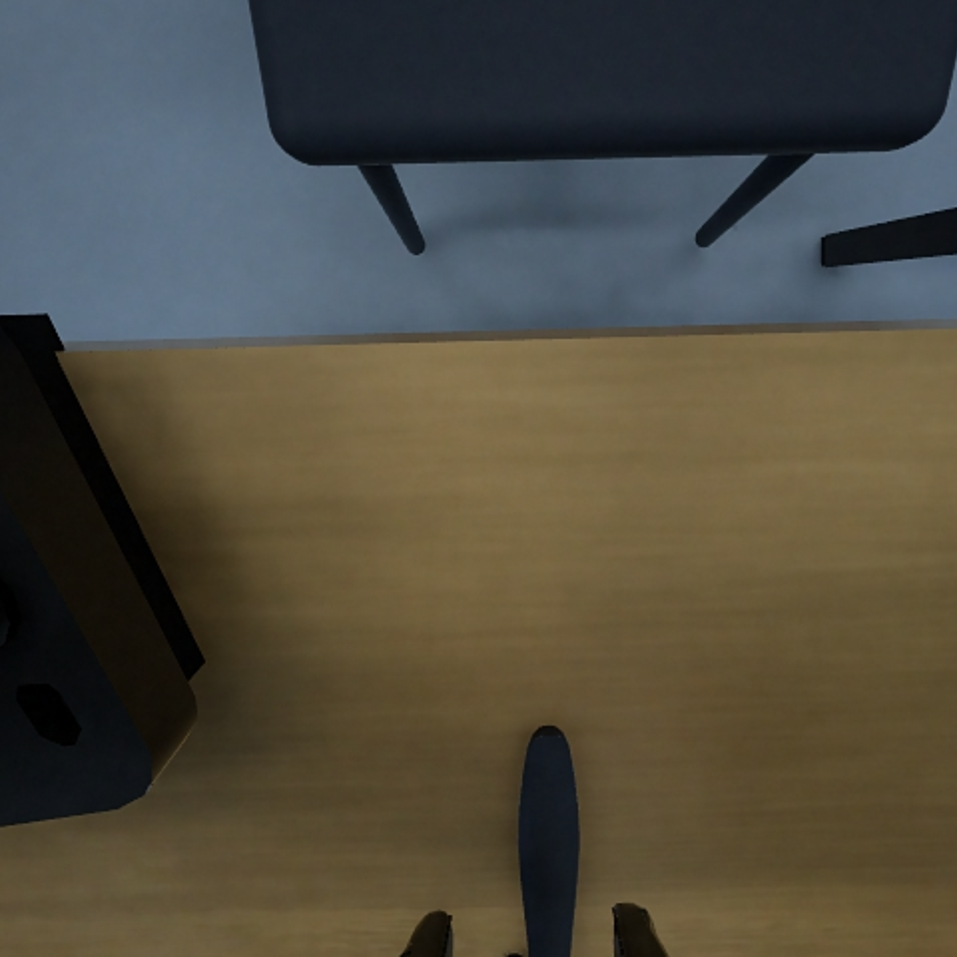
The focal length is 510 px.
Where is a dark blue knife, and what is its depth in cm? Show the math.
Pixel: (543, 784)
Endpoints: (518, 841), (580, 841)
Size in the image = 580 - 518 = 62 px
Actual size ~ 1.3 cm
Distance = focal length * actual size / size in the image = 510 * 1.3 / 62 = 10.7 cm
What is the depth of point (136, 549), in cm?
8.5
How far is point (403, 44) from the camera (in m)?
0.293
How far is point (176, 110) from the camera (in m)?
0.690
